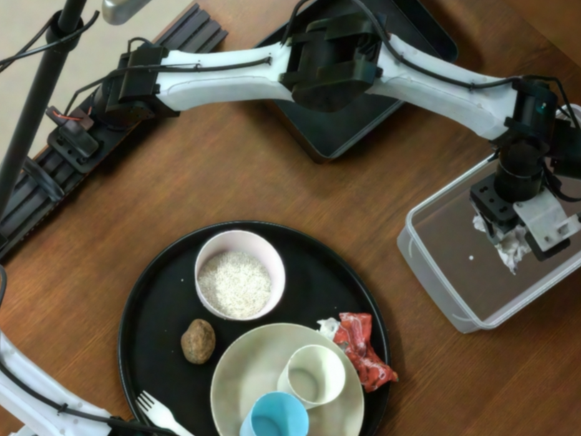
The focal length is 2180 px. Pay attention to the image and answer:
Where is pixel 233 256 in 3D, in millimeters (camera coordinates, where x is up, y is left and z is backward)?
(-50, 75, -2840)

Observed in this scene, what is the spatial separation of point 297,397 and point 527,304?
0.398 meters

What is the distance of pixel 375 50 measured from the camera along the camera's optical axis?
8.261ft

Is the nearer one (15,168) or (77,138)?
(15,168)

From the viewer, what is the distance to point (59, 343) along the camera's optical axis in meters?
2.753

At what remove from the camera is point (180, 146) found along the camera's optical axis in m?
2.878

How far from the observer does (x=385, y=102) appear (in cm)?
297.7

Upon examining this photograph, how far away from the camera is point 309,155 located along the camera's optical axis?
2914 millimetres

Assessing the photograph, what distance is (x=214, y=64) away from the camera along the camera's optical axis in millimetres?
2640

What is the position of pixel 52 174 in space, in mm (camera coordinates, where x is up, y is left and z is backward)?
(56, 305, -2802)

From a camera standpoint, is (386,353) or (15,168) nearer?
(15,168)

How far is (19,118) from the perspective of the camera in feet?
7.659

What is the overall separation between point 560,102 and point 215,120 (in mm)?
503

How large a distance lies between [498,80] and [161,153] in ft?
1.728

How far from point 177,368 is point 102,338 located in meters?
0.103

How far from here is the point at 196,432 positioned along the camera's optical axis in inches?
108.79

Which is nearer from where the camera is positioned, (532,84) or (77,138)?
(532,84)
